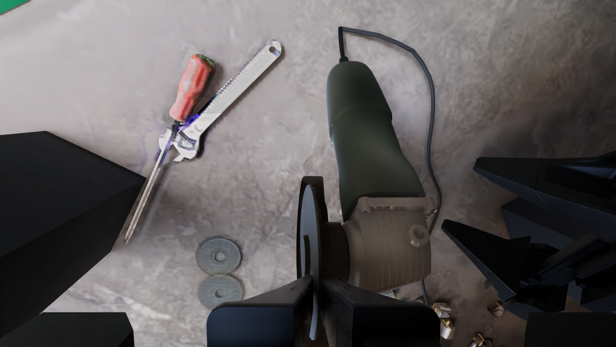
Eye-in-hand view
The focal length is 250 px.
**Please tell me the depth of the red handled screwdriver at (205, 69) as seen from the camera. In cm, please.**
33.2

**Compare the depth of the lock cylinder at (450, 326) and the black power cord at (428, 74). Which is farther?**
lock cylinder

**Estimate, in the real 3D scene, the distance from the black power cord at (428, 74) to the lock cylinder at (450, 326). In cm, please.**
48.2

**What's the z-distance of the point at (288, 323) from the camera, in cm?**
8.3

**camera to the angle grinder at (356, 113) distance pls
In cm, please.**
24.0

